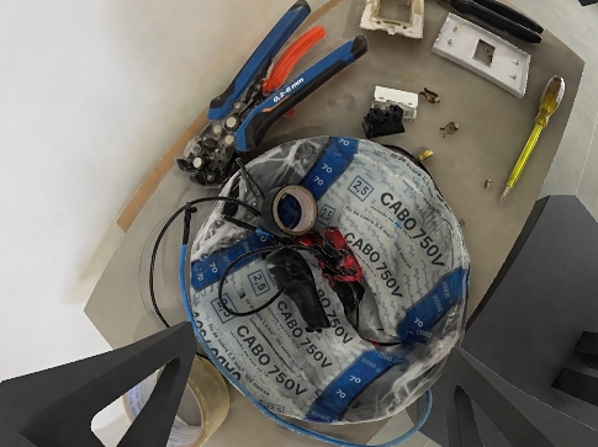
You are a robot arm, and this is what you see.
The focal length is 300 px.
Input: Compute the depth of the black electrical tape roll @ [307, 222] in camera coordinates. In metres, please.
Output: 0.237 metres
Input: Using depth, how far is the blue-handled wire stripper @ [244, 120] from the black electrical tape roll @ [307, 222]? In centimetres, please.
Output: 11.6 centimetres
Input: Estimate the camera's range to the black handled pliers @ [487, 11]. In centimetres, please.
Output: 28.0 centimetres
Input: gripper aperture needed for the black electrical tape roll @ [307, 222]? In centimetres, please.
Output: 4.4 centimetres
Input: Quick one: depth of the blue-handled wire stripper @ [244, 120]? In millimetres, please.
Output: 257 millimetres
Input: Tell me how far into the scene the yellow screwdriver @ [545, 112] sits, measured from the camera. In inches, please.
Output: 10.4 inches
